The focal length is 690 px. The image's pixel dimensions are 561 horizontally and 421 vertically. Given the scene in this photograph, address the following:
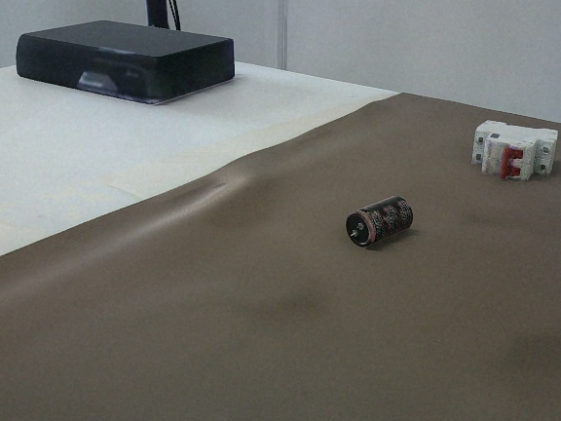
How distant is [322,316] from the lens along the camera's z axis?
17.78 inches

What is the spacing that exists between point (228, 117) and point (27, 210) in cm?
31.4

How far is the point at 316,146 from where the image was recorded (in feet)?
2.46

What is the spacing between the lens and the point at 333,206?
0.61m

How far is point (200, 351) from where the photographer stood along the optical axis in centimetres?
41.6

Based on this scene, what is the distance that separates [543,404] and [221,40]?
29.57 inches

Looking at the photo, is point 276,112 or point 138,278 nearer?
point 138,278

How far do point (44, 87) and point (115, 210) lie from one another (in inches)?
18.07

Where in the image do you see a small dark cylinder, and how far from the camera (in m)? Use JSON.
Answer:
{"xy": [390, 218], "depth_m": 0.534}

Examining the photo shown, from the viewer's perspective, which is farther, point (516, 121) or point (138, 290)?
point (516, 121)

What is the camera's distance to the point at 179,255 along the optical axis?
0.52 m

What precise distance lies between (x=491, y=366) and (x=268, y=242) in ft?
0.69

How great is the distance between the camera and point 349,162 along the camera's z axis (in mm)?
704

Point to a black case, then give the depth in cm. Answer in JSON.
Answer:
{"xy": [118, 68], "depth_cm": 91.4}

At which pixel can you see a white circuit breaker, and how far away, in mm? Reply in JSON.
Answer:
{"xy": [511, 152], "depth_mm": 652}

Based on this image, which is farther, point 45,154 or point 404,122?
point 404,122

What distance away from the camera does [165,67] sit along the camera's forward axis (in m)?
0.90

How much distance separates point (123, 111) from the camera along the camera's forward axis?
2.878ft

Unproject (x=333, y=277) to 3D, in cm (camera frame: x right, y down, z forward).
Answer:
(3.8, 4.8, 49.9)

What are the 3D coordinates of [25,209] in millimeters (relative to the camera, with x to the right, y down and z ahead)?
(-221, -1, 610)
